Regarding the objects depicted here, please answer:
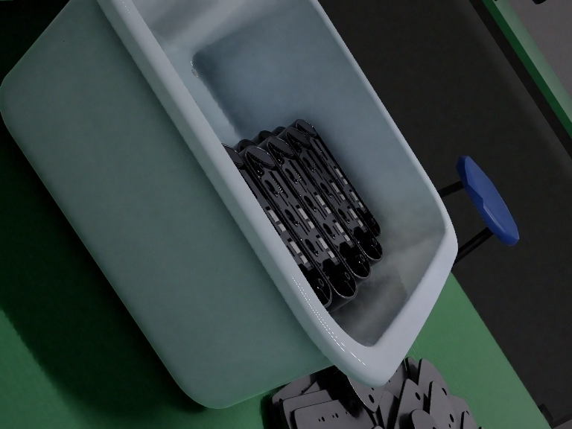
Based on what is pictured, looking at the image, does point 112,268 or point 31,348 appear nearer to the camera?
point 31,348

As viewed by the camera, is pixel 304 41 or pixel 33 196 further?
pixel 304 41

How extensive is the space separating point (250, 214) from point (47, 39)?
10.9 cm

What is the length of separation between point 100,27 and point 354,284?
17.6cm

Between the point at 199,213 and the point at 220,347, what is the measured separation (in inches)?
2.10

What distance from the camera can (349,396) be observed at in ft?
1.700

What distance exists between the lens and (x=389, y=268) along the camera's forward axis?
1.810ft

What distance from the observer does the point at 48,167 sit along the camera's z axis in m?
0.387

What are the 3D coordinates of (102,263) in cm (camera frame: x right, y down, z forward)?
(-7.3, 1.9, 39.1)

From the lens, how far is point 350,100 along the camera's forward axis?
1.986ft

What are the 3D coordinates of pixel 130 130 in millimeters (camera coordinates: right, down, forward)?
(-58, -31, 371)

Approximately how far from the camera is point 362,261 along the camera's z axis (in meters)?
0.489

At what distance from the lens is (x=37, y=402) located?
329mm

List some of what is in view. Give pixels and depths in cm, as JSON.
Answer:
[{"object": "black housing", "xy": [290, 158], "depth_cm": 50.7}]

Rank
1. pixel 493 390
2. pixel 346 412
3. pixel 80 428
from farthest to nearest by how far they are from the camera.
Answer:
1. pixel 493 390
2. pixel 346 412
3. pixel 80 428

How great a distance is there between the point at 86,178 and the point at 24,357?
79mm

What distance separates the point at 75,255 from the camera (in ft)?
1.295

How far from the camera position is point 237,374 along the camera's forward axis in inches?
15.10
